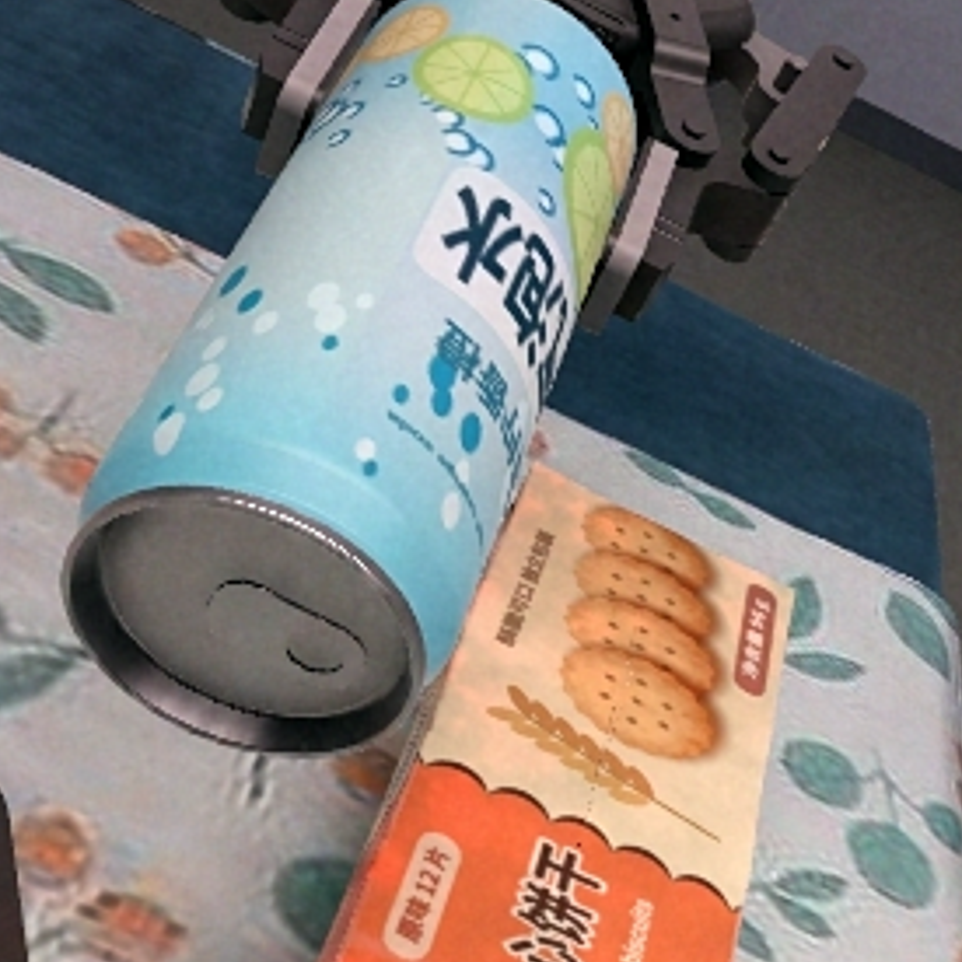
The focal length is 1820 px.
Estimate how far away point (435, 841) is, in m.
0.40
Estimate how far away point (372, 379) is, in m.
0.25
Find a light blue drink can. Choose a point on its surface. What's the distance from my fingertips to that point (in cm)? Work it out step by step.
Where the fingertips would meet: pixel (611, 861), depth ≈ 13.7 cm
Light blue drink can: pixel (243, 529), depth ≈ 24.1 cm
Forward = object depth − fingertip depth = 24.1 − 13.7 = 10.4 cm
Right of the fingertips ≈ -5.4 cm
Down from the fingertips ≈ -2.7 cm
Distance = √(forward² + right² + down²) = √(10.4² + (-5.4)² + (-2.7)²) = 12.0 cm
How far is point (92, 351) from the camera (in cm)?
57.1
